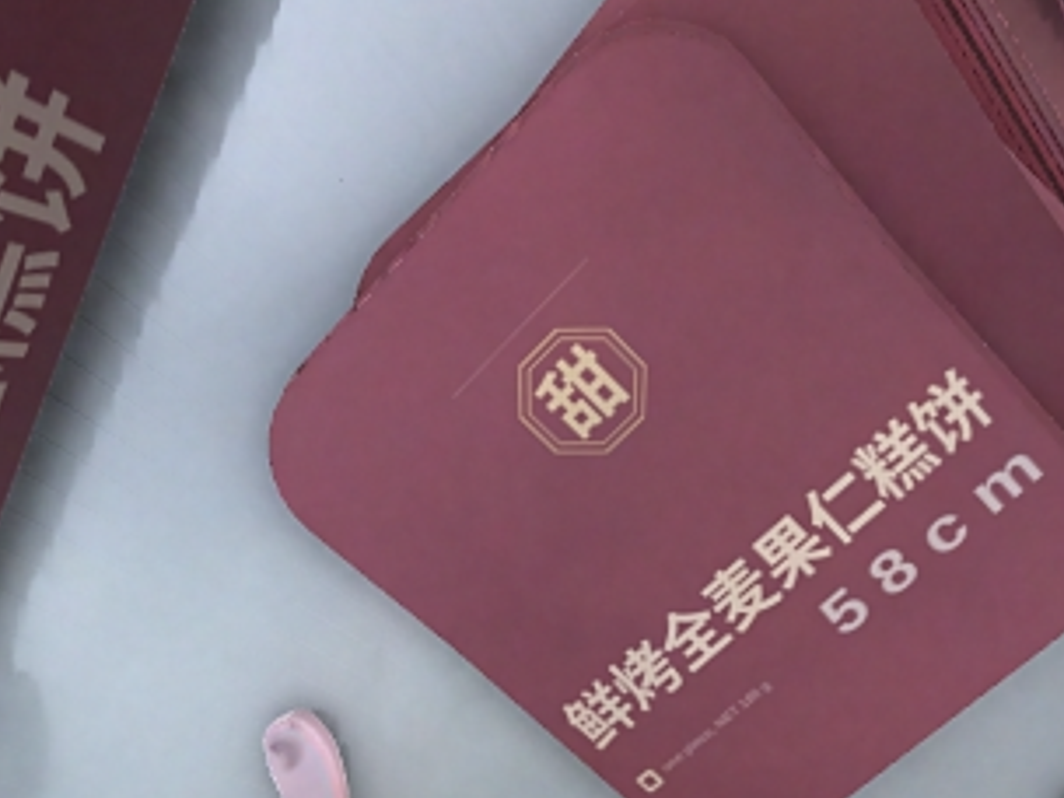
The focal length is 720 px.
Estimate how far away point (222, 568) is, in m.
0.204
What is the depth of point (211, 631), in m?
0.206
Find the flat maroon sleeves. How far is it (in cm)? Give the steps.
Position in the image: (761, 586)
Edges: (445, 199), (913, 745)
Apparent size = √((913 − 445)² + (745 − 199)²) = 719 px
Physical size ≈ 19.8 cm
Depth = focal length × physical size / apparent size = 720 × 19.8 / 719 = 19.8 cm
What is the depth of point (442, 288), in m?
0.179
